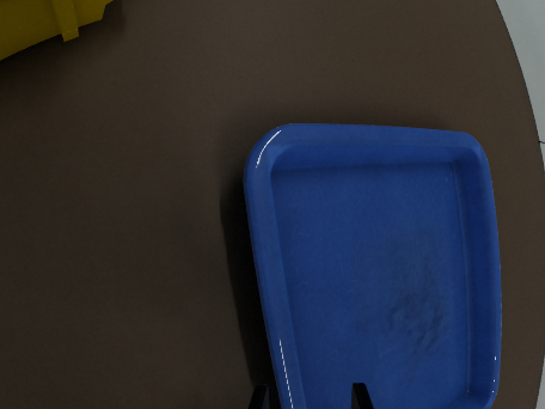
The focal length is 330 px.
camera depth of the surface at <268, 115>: 245 millimetres
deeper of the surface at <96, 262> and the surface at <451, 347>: the surface at <451, 347>
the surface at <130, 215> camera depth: 204 millimetres
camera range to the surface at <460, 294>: 299 millimetres
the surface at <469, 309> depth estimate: 302 millimetres
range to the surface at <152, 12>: 218 millimetres
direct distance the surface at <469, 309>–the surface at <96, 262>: 359 millimetres
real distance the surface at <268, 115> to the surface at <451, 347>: 297 millimetres
